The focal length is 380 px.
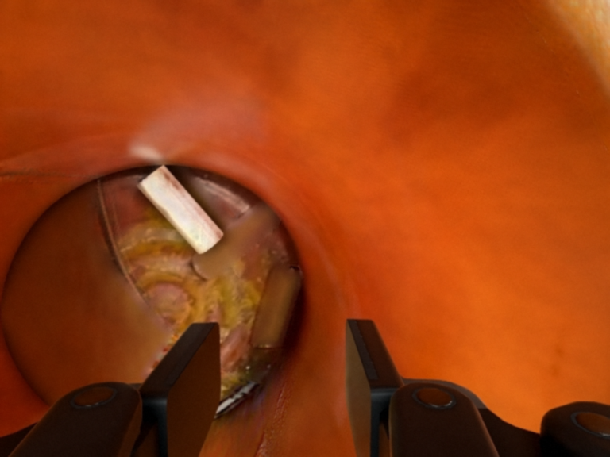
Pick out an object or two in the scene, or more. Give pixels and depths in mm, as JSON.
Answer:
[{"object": "short tube", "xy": [172, 209], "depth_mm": 249}]

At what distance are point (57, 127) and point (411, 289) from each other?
0.17 m

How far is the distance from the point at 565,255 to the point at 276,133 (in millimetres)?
111

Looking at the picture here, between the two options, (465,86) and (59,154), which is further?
(59,154)

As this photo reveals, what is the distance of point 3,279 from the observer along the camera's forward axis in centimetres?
23.9

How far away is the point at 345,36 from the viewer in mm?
90

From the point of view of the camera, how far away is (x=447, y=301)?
159mm

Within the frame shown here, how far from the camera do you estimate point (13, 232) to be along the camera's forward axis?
22.3 cm

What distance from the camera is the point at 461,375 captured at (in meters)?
0.16

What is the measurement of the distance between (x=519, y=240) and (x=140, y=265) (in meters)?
0.23

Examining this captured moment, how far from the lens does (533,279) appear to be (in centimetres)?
11.8

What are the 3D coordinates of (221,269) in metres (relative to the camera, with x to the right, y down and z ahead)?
(-0.062, 0.030, 0.286)

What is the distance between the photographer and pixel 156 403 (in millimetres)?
61

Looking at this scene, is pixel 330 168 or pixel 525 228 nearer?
pixel 525 228

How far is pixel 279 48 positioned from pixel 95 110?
3.67 inches

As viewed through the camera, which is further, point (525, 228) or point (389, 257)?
point (389, 257)

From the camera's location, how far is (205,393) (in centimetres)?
8.4

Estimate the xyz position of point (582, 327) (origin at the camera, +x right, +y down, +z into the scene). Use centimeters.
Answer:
(8.0, 2.9, 11.1)
